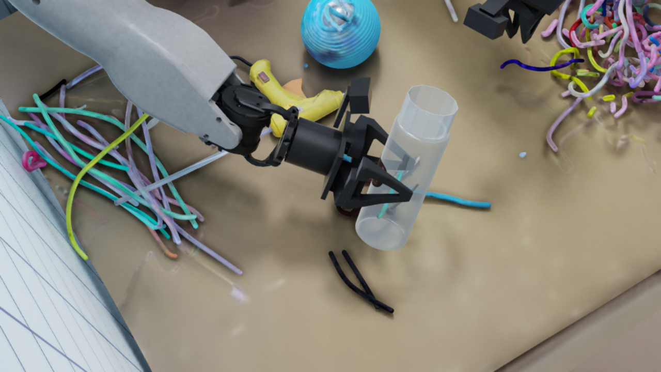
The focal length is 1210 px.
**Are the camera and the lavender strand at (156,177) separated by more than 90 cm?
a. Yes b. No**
a.

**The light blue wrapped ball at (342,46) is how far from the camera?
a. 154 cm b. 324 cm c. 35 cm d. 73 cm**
a.

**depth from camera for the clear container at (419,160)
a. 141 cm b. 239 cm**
a.

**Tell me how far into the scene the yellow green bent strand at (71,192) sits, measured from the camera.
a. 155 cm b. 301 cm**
a.

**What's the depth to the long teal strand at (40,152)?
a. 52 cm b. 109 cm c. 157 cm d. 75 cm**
c.

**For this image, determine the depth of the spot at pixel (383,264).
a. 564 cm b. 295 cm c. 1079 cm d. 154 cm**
d.

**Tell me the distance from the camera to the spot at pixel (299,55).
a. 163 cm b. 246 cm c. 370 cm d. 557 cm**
a.

